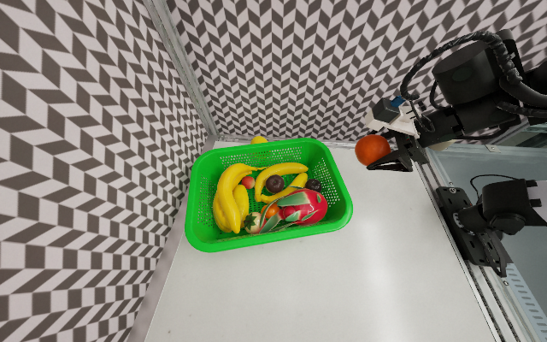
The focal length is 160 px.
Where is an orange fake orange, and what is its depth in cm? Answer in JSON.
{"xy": [364, 150], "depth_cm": 35.2}
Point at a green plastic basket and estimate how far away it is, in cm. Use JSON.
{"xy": [214, 167], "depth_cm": 47.4}
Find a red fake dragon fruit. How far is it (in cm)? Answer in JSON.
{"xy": [303, 208], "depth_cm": 36.5}
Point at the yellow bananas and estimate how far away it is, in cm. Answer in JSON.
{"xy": [224, 198], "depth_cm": 37.5}
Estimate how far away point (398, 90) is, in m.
0.463
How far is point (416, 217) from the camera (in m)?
0.451
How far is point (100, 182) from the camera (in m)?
0.269
